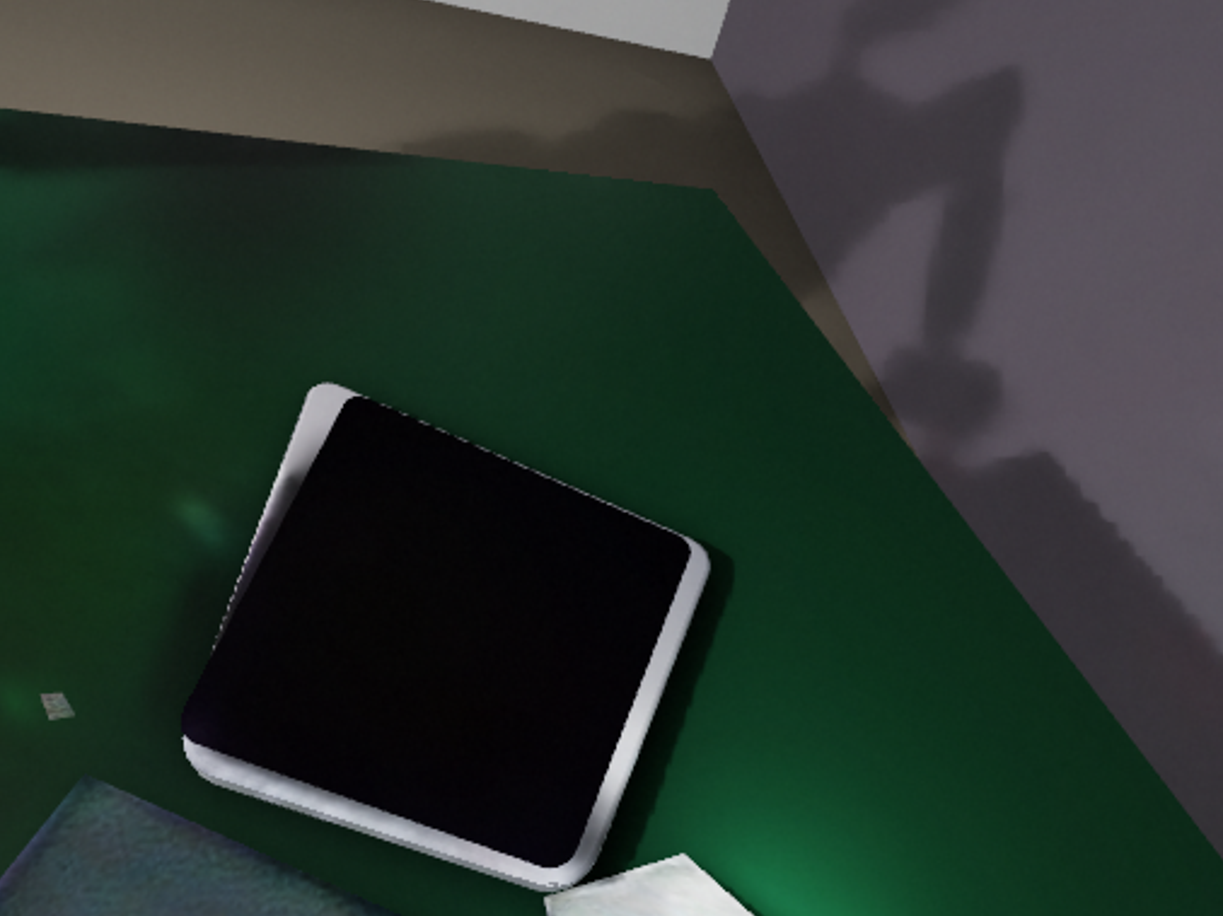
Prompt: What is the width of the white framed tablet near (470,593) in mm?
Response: ~132 millimetres.

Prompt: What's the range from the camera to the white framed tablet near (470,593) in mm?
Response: ~232 millimetres.

